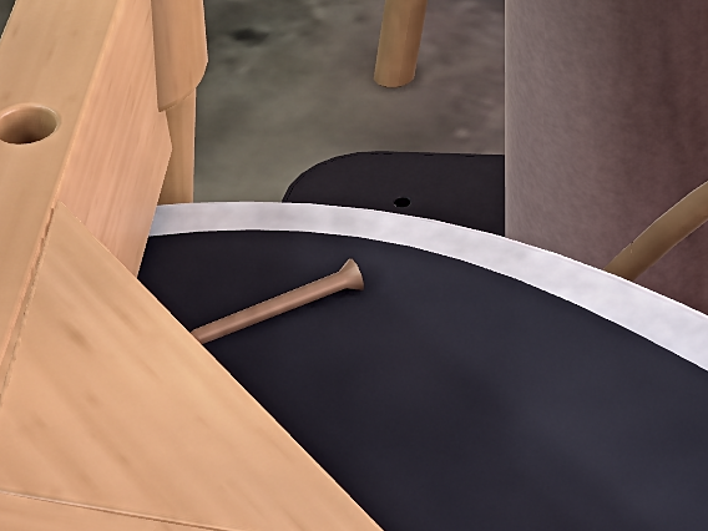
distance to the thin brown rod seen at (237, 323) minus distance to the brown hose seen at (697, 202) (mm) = -170
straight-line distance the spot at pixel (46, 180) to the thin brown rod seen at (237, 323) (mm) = 71
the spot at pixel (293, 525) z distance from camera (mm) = 332
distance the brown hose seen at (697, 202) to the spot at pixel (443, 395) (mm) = 212
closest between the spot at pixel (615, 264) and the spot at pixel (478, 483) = spot at pixel (478, 483)
